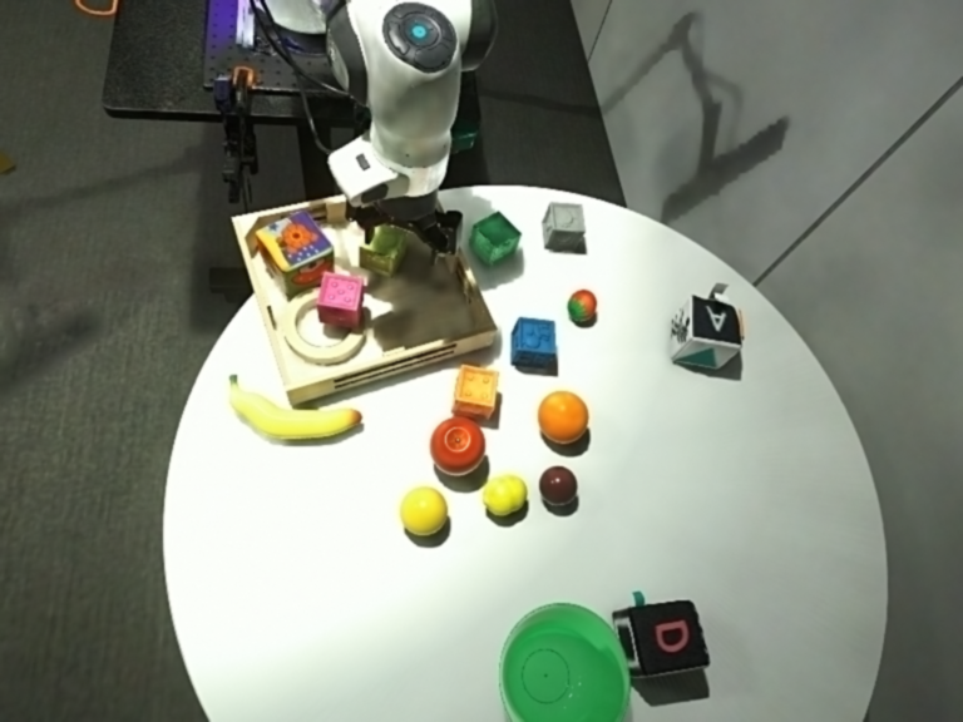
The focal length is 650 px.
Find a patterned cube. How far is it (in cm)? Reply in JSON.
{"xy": [710, 345], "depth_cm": 93.1}
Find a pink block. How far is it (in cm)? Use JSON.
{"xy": [331, 308], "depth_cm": 86.5}
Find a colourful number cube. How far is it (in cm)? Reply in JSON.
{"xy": [284, 251], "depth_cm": 86.7}
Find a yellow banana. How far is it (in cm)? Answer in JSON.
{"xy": [291, 429], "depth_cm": 81.8}
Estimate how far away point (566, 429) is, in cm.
85.5
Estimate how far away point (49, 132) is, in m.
1.854
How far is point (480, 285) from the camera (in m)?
0.996
